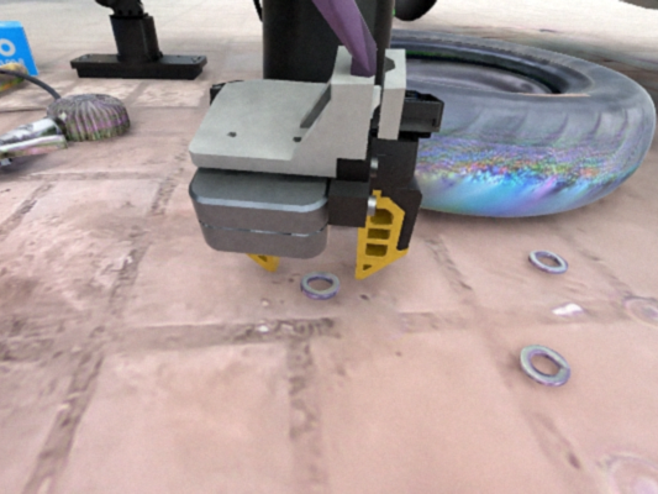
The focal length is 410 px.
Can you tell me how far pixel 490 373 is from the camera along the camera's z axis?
0.644 ft

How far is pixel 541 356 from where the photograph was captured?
0.672ft

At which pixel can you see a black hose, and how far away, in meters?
(8, 72), 0.521 meters

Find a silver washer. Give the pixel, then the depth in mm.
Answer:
[326, 277], 244 mm

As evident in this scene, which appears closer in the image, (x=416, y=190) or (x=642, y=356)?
(x=416, y=190)

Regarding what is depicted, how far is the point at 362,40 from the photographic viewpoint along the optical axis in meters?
0.09

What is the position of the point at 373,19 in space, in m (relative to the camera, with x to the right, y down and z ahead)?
(0.017, -0.089, 0.161)

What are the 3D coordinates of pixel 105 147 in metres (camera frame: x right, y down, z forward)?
(-0.226, -0.100, 0.406)

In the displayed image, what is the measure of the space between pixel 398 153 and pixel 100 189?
0.27 m

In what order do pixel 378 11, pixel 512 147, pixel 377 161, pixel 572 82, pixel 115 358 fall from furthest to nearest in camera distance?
pixel 572 82 > pixel 512 147 > pixel 115 358 > pixel 378 11 > pixel 377 161

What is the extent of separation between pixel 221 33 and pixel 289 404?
1.08 m

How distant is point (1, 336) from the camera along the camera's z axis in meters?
0.20

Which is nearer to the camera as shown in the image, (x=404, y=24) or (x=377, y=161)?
(x=377, y=161)

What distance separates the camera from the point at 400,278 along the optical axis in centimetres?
25.3

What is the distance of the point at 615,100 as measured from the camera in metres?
0.28

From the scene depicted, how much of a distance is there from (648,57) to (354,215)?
1127 mm

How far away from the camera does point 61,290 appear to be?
23.1cm

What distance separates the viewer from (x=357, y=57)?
0.09m

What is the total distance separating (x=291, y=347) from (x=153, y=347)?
6.9cm
